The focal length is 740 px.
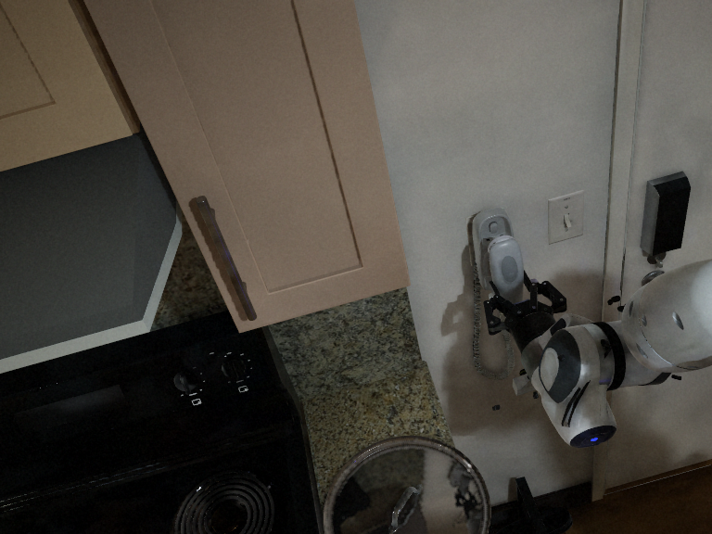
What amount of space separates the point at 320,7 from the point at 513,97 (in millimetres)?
573

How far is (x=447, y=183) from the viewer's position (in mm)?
1304

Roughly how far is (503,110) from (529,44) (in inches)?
4.59

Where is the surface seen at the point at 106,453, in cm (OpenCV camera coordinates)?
(-49.4, 36.9, 146.4)

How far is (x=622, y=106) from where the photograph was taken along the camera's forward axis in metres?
1.252

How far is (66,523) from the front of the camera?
1443 millimetres

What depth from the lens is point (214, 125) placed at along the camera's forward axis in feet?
2.591

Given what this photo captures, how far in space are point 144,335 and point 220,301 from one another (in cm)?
15.2

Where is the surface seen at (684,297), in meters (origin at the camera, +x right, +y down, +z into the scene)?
(0.328, 0.030, 0.738)

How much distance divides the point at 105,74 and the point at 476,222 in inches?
29.92

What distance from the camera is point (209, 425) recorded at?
4.808ft

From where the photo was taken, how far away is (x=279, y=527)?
4.454ft

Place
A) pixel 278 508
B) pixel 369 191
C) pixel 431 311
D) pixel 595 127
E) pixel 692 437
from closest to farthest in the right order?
pixel 369 191 < pixel 595 127 < pixel 278 508 < pixel 431 311 < pixel 692 437

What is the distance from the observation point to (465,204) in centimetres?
134.5

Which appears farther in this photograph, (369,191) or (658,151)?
(658,151)

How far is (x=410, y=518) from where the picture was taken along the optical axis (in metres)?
1.351

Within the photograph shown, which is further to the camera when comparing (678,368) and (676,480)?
(676,480)
